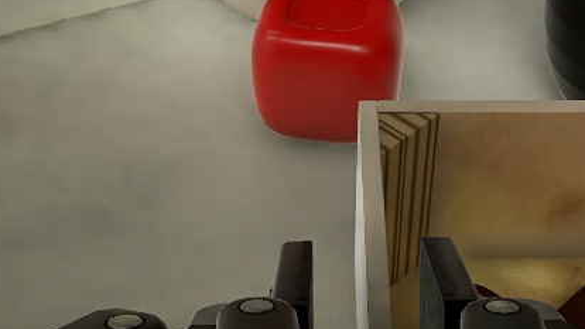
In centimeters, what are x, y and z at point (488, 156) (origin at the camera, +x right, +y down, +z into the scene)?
(5.3, -0.2, 24.5)

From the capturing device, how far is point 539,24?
1.238 feet

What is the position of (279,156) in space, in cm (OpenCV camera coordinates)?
(-0.5, -0.3, 32.0)

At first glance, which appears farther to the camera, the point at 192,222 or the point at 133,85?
the point at 133,85

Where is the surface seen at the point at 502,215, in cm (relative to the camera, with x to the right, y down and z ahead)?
(6.1, 1.5, 26.1)

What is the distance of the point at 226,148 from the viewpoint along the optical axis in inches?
12.73

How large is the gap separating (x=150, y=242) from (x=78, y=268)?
0.92 inches

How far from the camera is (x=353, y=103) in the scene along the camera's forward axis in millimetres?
304

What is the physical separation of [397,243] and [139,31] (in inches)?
6.90

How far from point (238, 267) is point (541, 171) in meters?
0.097

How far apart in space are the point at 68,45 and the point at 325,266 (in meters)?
0.160

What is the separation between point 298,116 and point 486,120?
0.089 meters

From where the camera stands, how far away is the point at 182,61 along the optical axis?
364 mm

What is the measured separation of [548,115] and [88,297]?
0.144m

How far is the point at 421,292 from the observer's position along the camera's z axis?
17.6 centimetres

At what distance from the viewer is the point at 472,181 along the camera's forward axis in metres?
0.252

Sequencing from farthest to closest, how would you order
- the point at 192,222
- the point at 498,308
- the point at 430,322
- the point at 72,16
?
1. the point at 72,16
2. the point at 192,222
3. the point at 430,322
4. the point at 498,308

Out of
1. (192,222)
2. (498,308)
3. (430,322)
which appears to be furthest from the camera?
(192,222)

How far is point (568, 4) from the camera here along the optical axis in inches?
11.64

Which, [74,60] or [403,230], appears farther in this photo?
[74,60]

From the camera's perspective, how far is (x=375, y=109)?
0.237 metres

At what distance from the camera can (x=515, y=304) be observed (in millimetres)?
133

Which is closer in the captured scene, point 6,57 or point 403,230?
point 403,230
